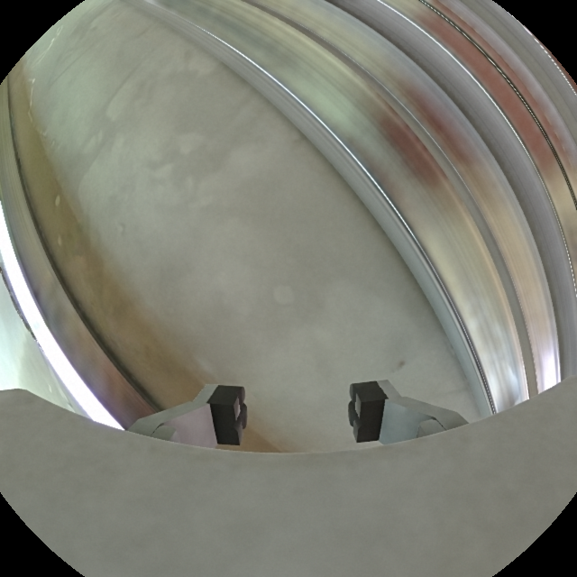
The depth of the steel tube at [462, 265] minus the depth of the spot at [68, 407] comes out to -0.154 m.
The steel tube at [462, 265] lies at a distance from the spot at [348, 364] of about 0.129 m.
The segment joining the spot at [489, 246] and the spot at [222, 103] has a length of 0.272 m.
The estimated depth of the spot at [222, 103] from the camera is 0.170 m.
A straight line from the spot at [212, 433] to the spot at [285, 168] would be 0.184 m long.
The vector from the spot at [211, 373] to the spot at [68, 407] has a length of 0.375 m.
